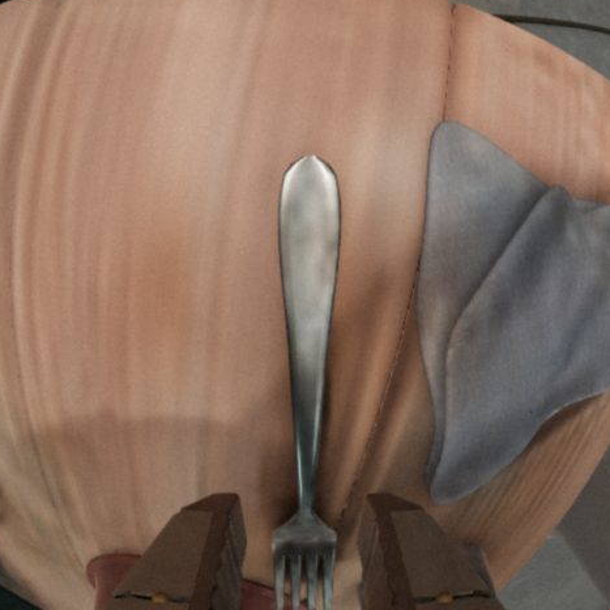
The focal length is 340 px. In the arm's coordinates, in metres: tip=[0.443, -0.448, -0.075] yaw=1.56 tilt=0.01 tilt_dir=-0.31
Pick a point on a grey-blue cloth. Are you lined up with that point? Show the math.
Grey-blue cloth: pixel (483, 290)
Where the gripper would land: (302, 473)
Error right in the picture ≈ 0.054 m
Error up in the picture ≈ 0.062 m
Picture right, in the arm's axes = (cos(yaw), sin(yaw)) = (cos(1.56), sin(1.56)) = (0.011, 1.000)
Picture up, in the arm's axes = (-sin(yaw), cos(yaw)) = (-1.000, 0.011)
Move = error right × picture right + error up × picture up = 0.054 × (0.011, 1.000) + 0.062 × (-1.000, 0.011) = (-0.061, 0.055) m
Goal = tip + move = (0.443, -0.448) + (-0.061, 0.055) = (0.382, -0.393) m
Distance to move = √((-0.061)² + 0.055²) = 0.082 m
Lined up (within 0.02 m)? 0.082 ≥ 0.02, so no
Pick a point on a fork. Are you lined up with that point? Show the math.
Fork: pixel (308, 175)
Where the gripper would land: (302, 473)
Error right in the picture ≈ 0.002 m
Error up in the picture ≈ 0.093 m
Picture right, in the arm's axes = (cos(yaw), sin(yaw)) = (cos(1.56), sin(1.56)) = (0.011, 1.000)
Picture up, in the arm's axes = (-sin(yaw), cos(yaw)) = (-1.000, 0.011)
Move = error right × picture right + error up × picture up = 0.002 × (0.011, 1.000) + 0.093 × (-1.000, 0.011) = (-0.093, 0.003) m
Goal = tip + move = (0.443, -0.448) + (-0.093, 0.003) = (0.350, -0.445) m
Distance to move = √((-0.093)² + 0.003²) = 0.093 m
Lined up (within 0.02 m)? 0.093 ≥ 0.02, so no
